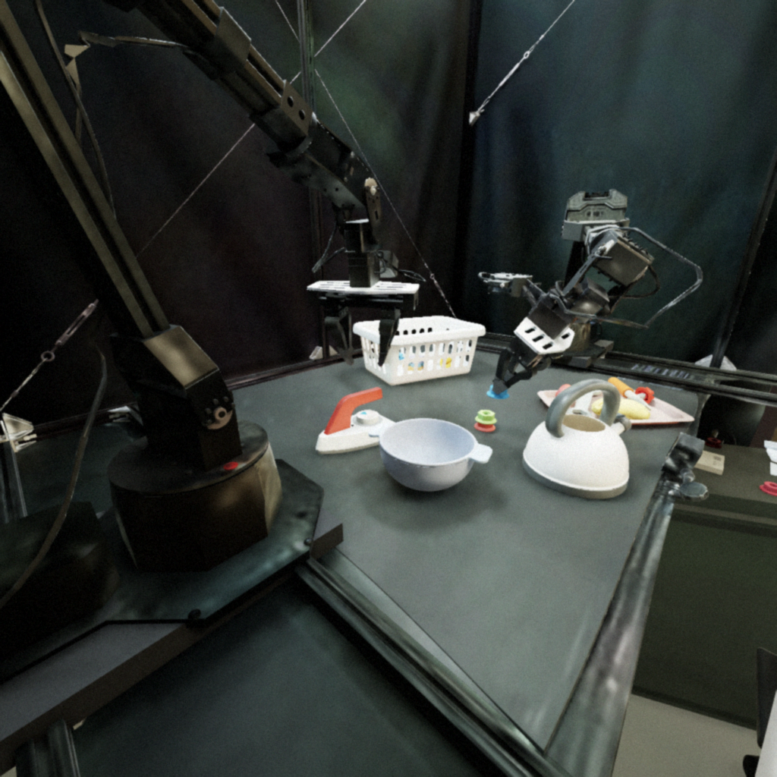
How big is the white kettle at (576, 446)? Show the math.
Real size ≈ 13.6 cm
Edges: (574, 496), (579, 381)
Apparent size = √((579 − 574)² + (496 − 381)²) = 115 px
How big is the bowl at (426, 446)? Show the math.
Real size ≈ 12.8 cm
Edges: (380, 454), (491, 454)
Apparent size = 491 − 380 = 111 px
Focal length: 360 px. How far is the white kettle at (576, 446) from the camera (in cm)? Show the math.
Depth = focal length × real size ÷ apparent size = 360 × 13.6 ÷ 115 = 42.6 cm
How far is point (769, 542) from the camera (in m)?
0.68
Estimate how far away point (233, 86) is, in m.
0.30
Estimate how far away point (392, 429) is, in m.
0.48
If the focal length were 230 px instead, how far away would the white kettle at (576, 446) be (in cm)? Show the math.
Depth = focal length × real size ÷ apparent size = 230 × 13.6 ÷ 115 = 27.2 cm
